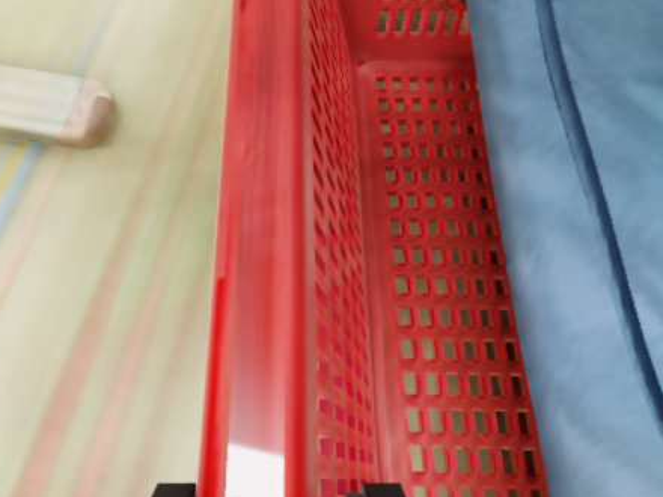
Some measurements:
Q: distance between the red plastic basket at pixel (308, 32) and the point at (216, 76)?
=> Somewhere around 12.0 cm.
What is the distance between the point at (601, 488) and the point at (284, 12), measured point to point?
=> approx 11.1 cm
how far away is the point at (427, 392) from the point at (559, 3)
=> About 13.4 cm apart.
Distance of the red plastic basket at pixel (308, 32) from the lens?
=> The depth is 13.4 cm.
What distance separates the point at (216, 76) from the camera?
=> Depth: 24.2 cm.
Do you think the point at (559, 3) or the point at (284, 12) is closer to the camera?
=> The nearer one is the point at (559, 3).
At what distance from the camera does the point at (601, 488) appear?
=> The camera is 7.9 cm from the point at (601, 488).
